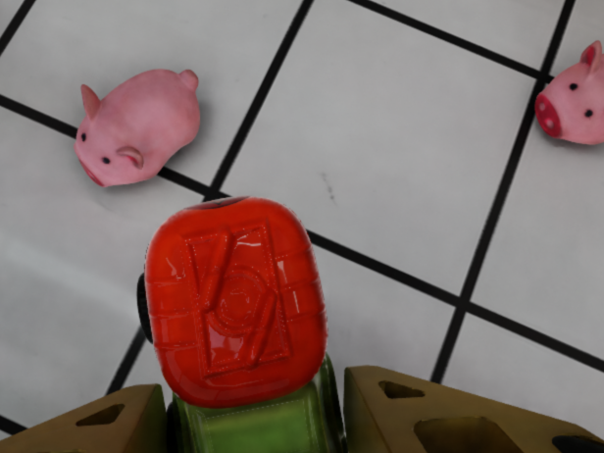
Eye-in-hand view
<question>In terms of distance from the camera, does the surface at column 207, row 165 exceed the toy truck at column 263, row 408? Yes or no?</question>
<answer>Yes.</answer>
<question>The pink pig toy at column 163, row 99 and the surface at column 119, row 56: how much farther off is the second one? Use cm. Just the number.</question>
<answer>3.0</answer>
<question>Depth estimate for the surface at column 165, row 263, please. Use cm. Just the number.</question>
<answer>7.4</answer>
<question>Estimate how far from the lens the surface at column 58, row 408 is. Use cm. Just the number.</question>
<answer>18.0</answer>
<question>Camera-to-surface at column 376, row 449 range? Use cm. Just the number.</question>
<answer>7.3</answer>
